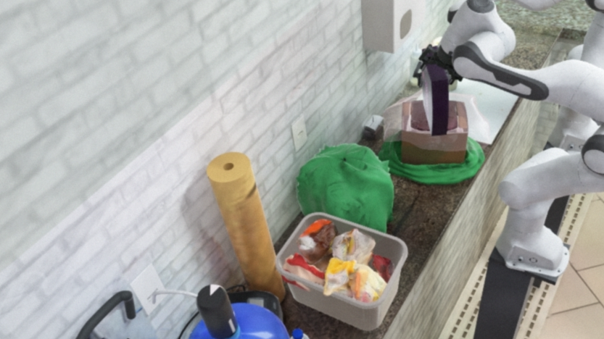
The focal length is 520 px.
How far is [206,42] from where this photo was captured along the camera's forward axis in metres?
1.330

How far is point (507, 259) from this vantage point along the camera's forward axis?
1.778 metres

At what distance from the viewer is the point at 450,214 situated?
198.0 cm

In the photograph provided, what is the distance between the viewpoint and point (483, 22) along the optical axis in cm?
138.9

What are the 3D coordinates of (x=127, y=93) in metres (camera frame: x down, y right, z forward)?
(-0.173, -0.392, 1.165)

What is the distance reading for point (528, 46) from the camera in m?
2.731

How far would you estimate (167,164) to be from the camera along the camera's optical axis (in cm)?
134.4

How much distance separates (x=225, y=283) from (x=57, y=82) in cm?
96.6

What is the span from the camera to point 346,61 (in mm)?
2015

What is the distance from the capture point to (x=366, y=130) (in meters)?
2.319

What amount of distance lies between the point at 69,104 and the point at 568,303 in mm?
2549

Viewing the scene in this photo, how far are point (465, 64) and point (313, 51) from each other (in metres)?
0.576

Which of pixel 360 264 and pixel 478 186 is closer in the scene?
pixel 360 264

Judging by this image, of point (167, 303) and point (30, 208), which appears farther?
point (167, 303)

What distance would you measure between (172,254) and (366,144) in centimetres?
113.1

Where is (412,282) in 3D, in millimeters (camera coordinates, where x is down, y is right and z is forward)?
(382, 370, 1779)

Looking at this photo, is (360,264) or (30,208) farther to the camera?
(360,264)
